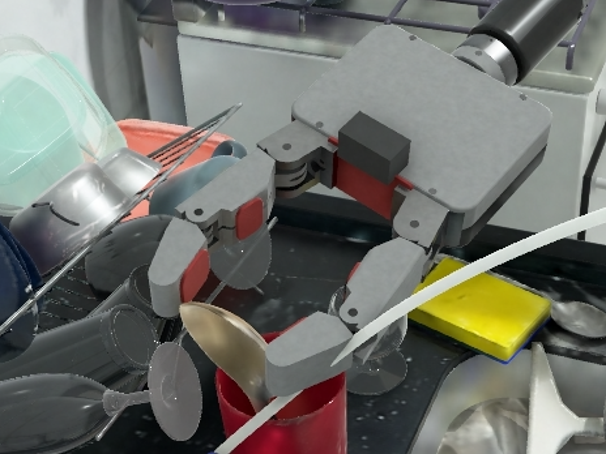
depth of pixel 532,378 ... 1.060 meters
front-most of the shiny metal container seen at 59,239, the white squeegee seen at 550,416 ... the shiny metal container
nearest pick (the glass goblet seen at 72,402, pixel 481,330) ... the glass goblet seen at 72,402
